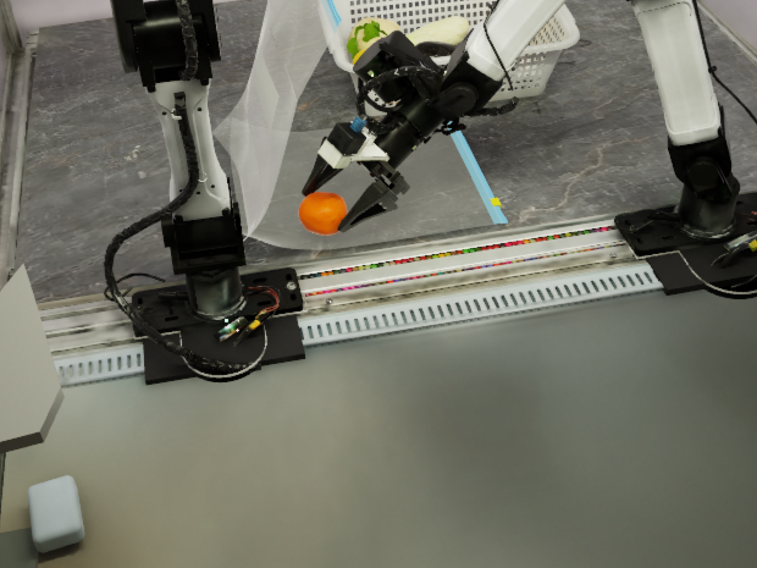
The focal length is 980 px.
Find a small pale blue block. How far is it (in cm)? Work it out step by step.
Location: (48, 518)
Edge pixels: (49, 480), (60, 547)
Size in the image = √((60 − 49)² + (547 − 480)²) = 68 px
Actual size ≈ 6.6 cm
Depth = focal length × actual size ÷ size in the image = 980 × 6.6 ÷ 68 = 95.1 cm
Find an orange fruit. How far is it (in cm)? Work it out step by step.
Location: (313, 208)
Edge pixels: (301, 202), (341, 221)
Size in the image = √((341 − 301)² + (221 − 202)²) = 44 px
Actual size ≈ 5.5 cm
Depth = focal length × actual size ÷ size in the image = 980 × 5.5 ÷ 44 = 122.5 cm
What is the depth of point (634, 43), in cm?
155.6
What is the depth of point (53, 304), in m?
1.20
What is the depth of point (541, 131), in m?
1.39
